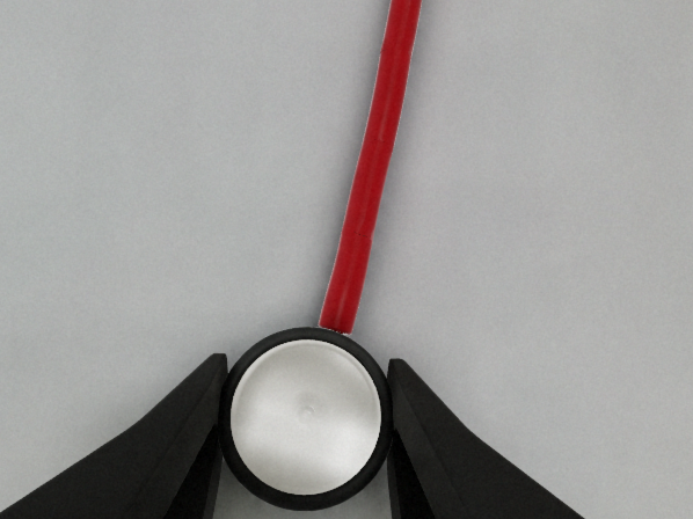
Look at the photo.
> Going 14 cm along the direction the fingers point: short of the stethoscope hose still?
no
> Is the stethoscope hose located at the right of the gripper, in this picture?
yes
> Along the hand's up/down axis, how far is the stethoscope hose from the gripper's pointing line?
Move 6.9 cm up.
